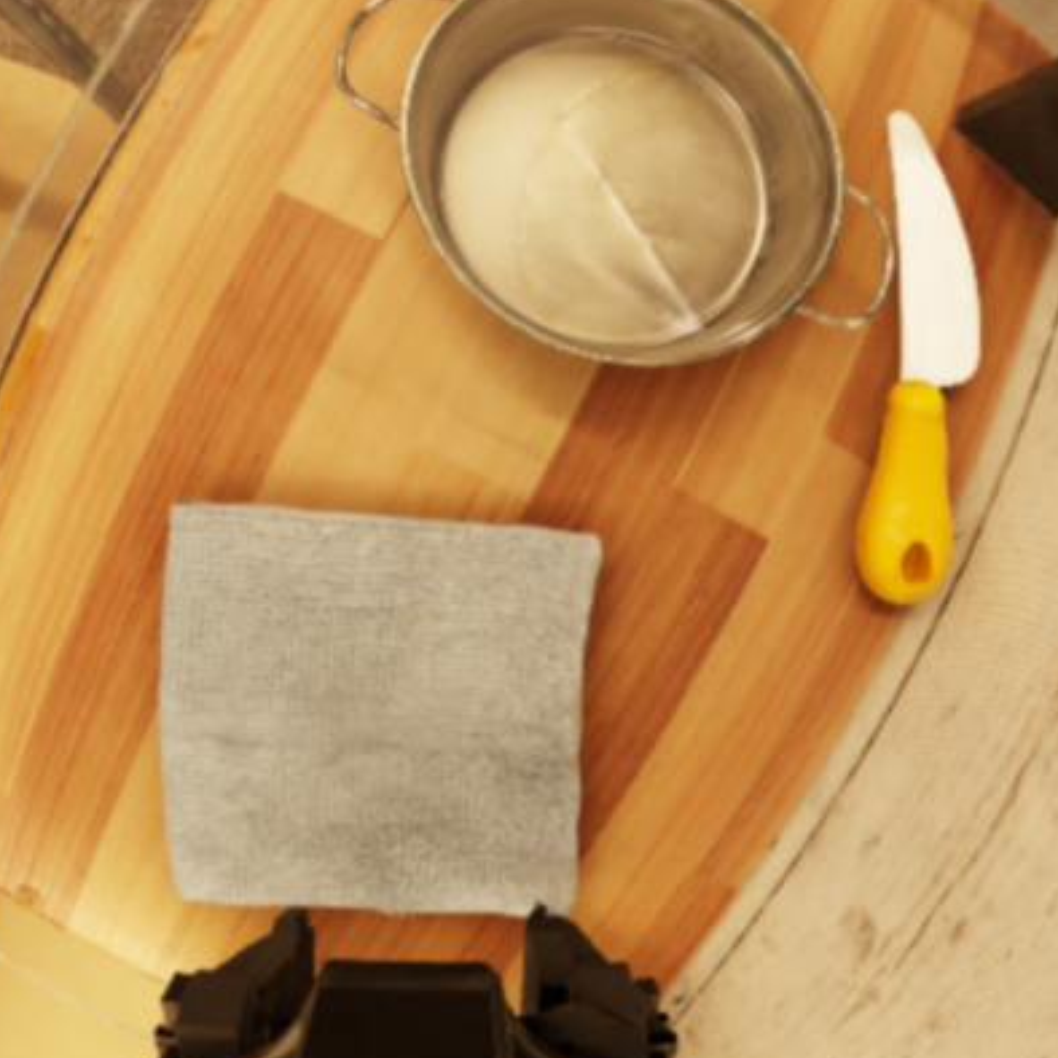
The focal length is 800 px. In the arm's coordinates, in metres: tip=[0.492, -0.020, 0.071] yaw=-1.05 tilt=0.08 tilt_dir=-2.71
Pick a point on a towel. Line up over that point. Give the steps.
Towel: at (455, 750)
Going straight down, the gripper lands at: (421, 902)
Error right in the image ≈ 0.008 m
Error up in the image ≈ 0.042 m
Image right, in the arm's axes = (cos(yaw), sin(yaw)) = (cos(-1.05), sin(-1.05)) = (0.498, -0.867)
Image up, in the arm's axes = (-sin(yaw), cos(yaw)) = (0.867, 0.498)
Move = error right × image right + error up × image up = 0.008 × (0.498, -0.867) + 0.042 × (0.867, 0.498) = (0.040, 0.014) m
Goal = tip + move = (0.492, -0.020) + (0.040, 0.014) = (0.532, -0.006) m
Length of the move = √(0.040² + 0.014²) = 0.042 m
Already lined up (within 0.02 m)? 0.042 ≥ 0.02, so no
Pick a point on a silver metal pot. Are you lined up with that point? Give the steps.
Silver metal pot: at (680, 159)
Going straight down, the gripper lands at: (421, 902)
Error right in the image ≈ 0.064 m
Error up in the image ≈ 0.187 m
Image right, in the arm's axes = (cos(yaw), sin(yaw)) = (cos(-1.05), sin(-1.05)) = (0.498, -0.867)
Image up, in the arm's axes = (-sin(yaw), cos(yaw)) = (0.867, 0.498)
Move = error right × image right + error up × image up = 0.064 × (0.498, -0.867) + 0.187 × (0.867, 0.498) = (0.194, 0.038) m
Goal = tip + move = (0.492, -0.020) + (0.194, 0.038) = (0.686, 0.018) m
Length of the move = √(0.194² + 0.038²) = 0.198 m
Lined up (within 0.02 m)? 0.198 ≥ 0.02, so no
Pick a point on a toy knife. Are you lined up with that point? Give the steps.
Toy knife: at (930, 342)
Going straight down, the gripper lands at: (421, 902)
Error right in the image ≈ 0.131 m
Error up in the image ≈ 0.144 m
Image right, in the arm's axes = (cos(yaw), sin(yaw)) = (cos(-1.05), sin(-1.05)) = (0.498, -0.867)
Image up, in the arm's axes = (-sin(yaw), cos(yaw)) = (0.867, 0.498)
Move = error right × image right + error up × image up = 0.131 × (0.498, -0.867) + 0.144 × (0.867, 0.498) = (0.190, -0.042) m
Goal = tip + move = (0.492, -0.020) + (0.190, -0.042) = (0.682, -0.062) m
Length of the move = √(0.190² + (-0.042)²) = 0.195 m
Lined up (within 0.02 m)? 0.195 ≥ 0.02, so no
